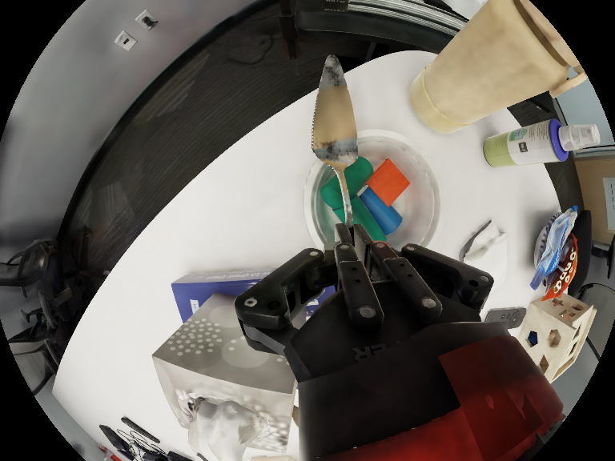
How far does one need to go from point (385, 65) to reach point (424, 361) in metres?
0.342

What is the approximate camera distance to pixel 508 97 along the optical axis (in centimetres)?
10.9

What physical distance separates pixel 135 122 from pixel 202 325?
5.018ft

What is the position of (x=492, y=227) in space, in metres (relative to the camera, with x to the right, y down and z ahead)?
(0.279, -0.004, 0.252)

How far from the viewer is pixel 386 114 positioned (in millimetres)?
250

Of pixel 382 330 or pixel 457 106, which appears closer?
pixel 382 330

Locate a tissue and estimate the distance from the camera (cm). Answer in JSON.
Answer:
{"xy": [229, 428], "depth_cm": 10.0}

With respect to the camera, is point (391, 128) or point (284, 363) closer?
point (284, 363)

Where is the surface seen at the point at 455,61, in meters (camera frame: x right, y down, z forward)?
(0.137, -0.157, 0.128)

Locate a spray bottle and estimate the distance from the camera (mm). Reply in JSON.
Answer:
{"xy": [537, 147], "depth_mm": 140}

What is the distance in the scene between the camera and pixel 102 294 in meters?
0.315

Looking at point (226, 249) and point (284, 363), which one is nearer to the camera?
point (284, 363)

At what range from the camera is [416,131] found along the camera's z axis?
0.251 m

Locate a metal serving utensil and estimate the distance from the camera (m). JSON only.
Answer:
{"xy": [342, 152], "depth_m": 0.171}

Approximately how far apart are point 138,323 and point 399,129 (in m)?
0.556

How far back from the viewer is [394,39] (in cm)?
22.2

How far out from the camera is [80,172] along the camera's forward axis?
936 mm

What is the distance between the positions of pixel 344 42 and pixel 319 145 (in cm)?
124.5

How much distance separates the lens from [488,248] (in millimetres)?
250

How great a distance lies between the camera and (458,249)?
0.272 meters
